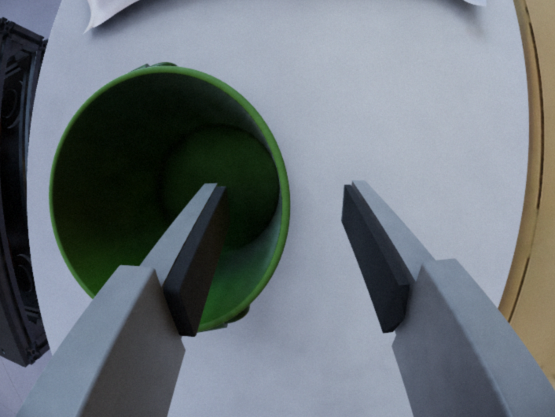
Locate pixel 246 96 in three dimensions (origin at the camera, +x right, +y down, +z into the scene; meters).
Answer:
(-0.018, -0.065, 0.150)

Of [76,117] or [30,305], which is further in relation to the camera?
[30,305]

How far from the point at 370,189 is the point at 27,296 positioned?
0.579 m

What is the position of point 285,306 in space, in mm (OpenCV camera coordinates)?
(5, 62, 167)

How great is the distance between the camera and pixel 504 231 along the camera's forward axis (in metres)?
0.160

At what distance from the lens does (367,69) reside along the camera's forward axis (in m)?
0.147

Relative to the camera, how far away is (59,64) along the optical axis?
0.477 feet

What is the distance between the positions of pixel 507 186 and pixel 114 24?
0.309 meters

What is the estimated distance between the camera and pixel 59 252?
16.4 cm

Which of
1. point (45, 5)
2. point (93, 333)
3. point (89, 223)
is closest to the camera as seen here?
point (93, 333)

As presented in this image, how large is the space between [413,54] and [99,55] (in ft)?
0.700

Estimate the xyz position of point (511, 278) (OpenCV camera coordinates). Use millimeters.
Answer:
(204, 59, 175)

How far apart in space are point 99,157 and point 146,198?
2.01 inches

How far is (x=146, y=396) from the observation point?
29mm

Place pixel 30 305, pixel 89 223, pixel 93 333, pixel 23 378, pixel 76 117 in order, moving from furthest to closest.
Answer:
pixel 23 378
pixel 30 305
pixel 89 223
pixel 76 117
pixel 93 333

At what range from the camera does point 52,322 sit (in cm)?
17.3

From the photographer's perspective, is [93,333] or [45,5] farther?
[45,5]

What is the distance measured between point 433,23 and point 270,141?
0.574 feet

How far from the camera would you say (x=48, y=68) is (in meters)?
0.146

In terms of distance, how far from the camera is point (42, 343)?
0.285m

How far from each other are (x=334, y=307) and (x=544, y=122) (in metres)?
0.225

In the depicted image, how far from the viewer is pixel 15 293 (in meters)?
0.247

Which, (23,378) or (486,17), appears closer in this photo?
(486,17)
